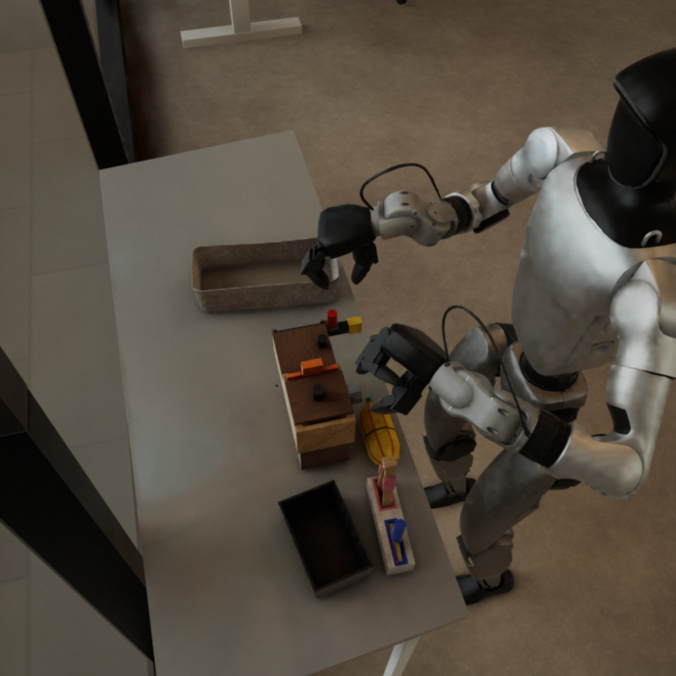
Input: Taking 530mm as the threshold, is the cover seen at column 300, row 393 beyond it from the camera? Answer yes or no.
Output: yes
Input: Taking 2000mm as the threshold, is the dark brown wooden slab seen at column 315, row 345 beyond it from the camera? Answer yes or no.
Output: no
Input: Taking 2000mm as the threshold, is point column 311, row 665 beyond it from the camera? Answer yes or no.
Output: no
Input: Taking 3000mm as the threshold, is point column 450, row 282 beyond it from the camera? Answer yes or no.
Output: no
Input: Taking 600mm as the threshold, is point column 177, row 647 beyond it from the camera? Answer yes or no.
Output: yes
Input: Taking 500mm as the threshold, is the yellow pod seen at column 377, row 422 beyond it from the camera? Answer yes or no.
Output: yes
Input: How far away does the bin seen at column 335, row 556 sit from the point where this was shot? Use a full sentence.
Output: Measured from the camera, the bin seen at column 335, row 556 is 939mm away.
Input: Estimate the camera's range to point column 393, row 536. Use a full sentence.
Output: Point column 393, row 536 lies at roughly 897mm from the camera.
